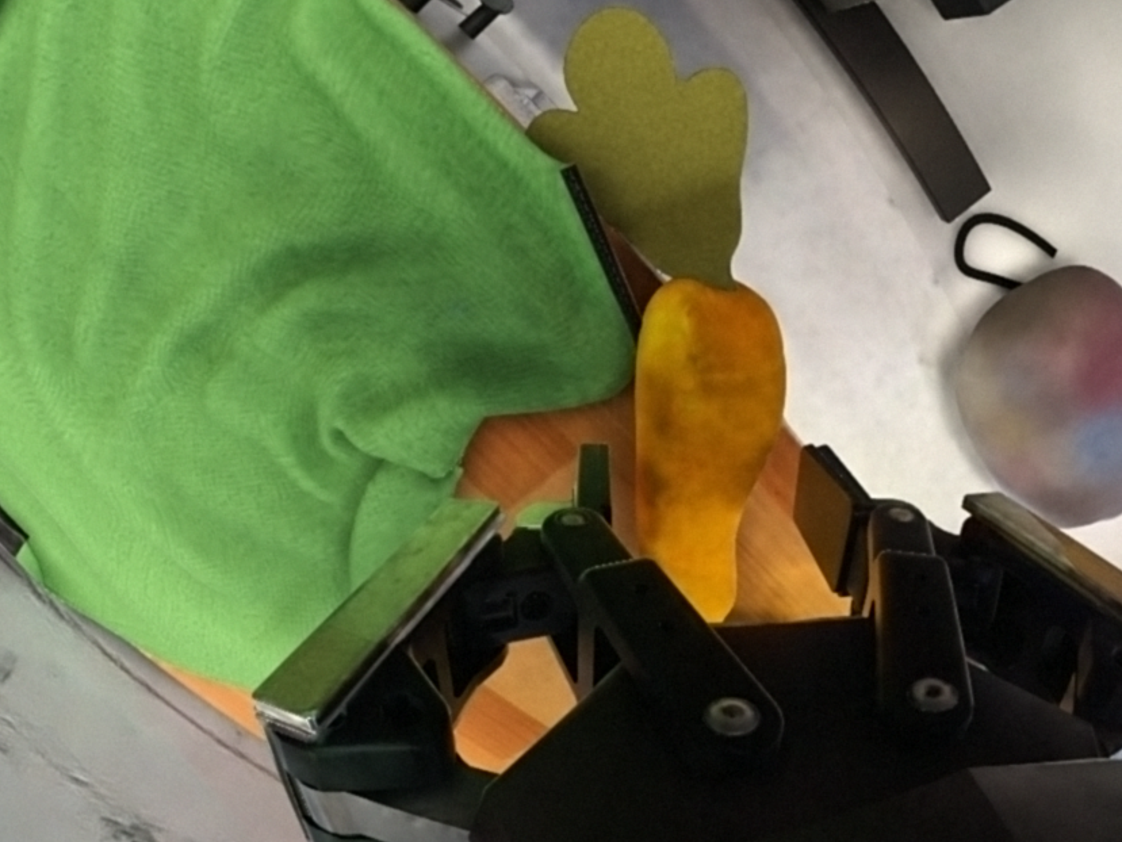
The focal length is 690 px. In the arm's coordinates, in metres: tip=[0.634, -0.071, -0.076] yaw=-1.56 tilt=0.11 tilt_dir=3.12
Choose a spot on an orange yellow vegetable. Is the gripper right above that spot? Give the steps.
Orange yellow vegetable: pixel (670, 195)
Where the gripper would land: (694, 439)
Gap right in the image ~ -0.010 m
Gap up in the image ~ 0.066 m
Image right, in the arm's axes = (cos(yaw), sin(yaw)) = (cos(-1.56), sin(-1.56)) = (0.011, -1.000)
Image up, in the arm's axes = (-sin(yaw), cos(yaw)) = (1.000, 0.011)
Move = gap right * image right + gap up * image up = -0.010 * (0.011, -1.000) + 0.066 * (1.000, 0.011) = (0.066, 0.011) m
Target = tip + move = (0.634, -0.071) + (0.066, 0.011) = (0.700, -0.060) m
Distance to move = sqrt(0.066**2 + 0.011**2) = 0.067 m
Lined up (within 0.02 m)? 0.067 >= 0.02, so no
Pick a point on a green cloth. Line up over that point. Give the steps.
Green cloth: pixel (210, 418)
Where the gripper would land: (694, 439)
Gap right in the image ~ -0.138 m
Gap up in the image ~ 0.007 m
Image right, in the arm's axes = (cos(yaw), sin(yaw)) = (cos(-1.56), sin(-1.56)) = (0.011, -1.000)
Image up, in the arm's axes = (-sin(yaw), cos(yaw)) = (1.000, 0.011)
Move = gap right * image right + gap up * image up = -0.138 * (0.011, -1.000) + 0.007 * (1.000, 0.011) = (0.005, 0.138) m
Target = tip + move = (0.634, -0.071) + (0.005, 0.138) = (0.639, 0.067) m
Distance to move = sqrt(0.005**2 + 0.138**2) = 0.138 m
Already lined up (within 0.02 m)? 0.138 >= 0.02, so no
